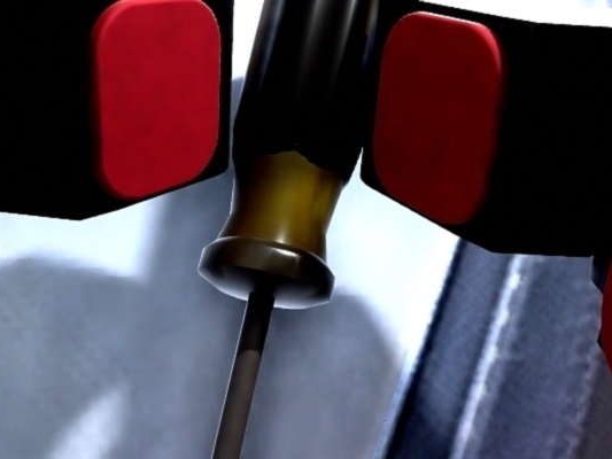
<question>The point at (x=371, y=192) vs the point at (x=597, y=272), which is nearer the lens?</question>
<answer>the point at (x=597, y=272)</answer>
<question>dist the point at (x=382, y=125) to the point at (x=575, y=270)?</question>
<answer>8.0 cm</answer>
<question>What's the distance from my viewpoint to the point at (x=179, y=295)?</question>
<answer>17.9 cm</answer>
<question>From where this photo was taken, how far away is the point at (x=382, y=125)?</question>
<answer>13.6 cm</answer>
